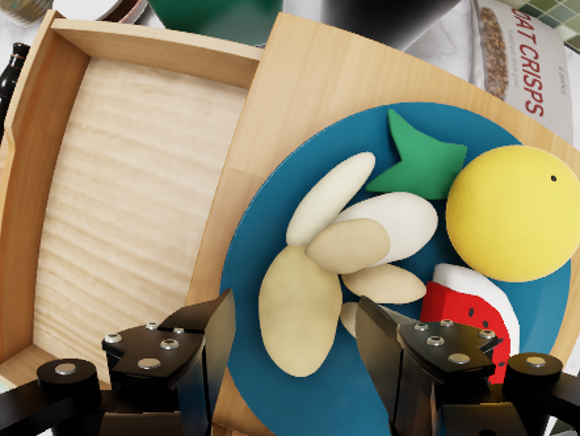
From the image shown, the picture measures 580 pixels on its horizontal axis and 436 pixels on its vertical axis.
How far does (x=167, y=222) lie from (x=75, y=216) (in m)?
0.10

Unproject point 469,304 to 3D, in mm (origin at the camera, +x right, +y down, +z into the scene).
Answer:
(102, 49, 163)

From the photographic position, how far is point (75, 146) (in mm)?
281

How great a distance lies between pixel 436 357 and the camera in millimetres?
63

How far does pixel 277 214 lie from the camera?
0.592ft

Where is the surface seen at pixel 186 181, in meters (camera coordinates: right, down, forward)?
(-0.093, -0.033, 0.286)

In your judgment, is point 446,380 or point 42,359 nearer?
point 446,380

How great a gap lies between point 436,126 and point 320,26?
9.6 cm

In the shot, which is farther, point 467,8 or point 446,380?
point 467,8

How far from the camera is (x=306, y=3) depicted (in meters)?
0.31

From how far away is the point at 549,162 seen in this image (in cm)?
13.2

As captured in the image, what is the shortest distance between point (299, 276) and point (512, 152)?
0.13 metres

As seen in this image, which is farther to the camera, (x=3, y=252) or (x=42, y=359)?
(x=42, y=359)

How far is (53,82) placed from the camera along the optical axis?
23.3 cm

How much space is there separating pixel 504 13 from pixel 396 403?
0.44 metres

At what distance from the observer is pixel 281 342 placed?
0.508 ft

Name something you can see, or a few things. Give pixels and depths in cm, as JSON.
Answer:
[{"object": "yellow toy lemon", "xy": [524, 204], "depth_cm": 12.8}, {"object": "beige toy food", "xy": [311, 255], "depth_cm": 15.9}]

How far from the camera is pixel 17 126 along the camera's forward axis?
0.21 metres
